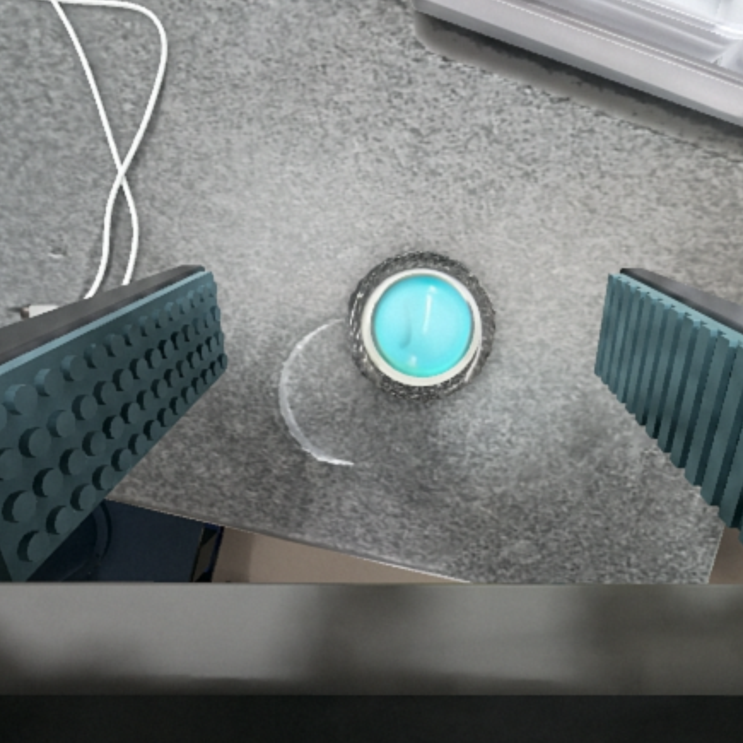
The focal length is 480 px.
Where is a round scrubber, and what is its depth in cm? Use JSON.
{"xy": [400, 303], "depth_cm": 24.3}
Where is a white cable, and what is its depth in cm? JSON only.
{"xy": [110, 202], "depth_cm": 27.9}
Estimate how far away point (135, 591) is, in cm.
2.2
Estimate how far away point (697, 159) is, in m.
0.294
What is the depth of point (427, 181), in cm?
29.0
